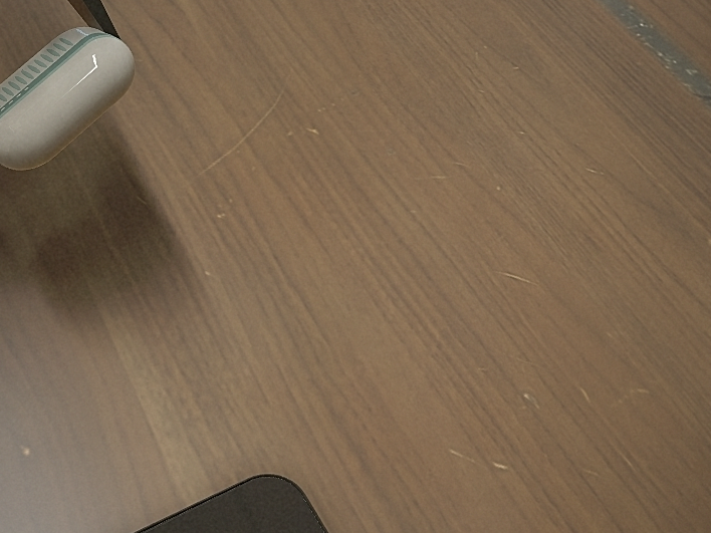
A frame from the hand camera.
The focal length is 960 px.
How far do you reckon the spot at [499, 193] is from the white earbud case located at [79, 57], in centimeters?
It comes to 21.9 cm.

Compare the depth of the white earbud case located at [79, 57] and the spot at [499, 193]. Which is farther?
The spot at [499, 193], it's more distant.

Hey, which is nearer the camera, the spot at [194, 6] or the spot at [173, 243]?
The spot at [173, 243], I think.

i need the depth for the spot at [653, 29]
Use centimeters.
Close to 57.6 cm.

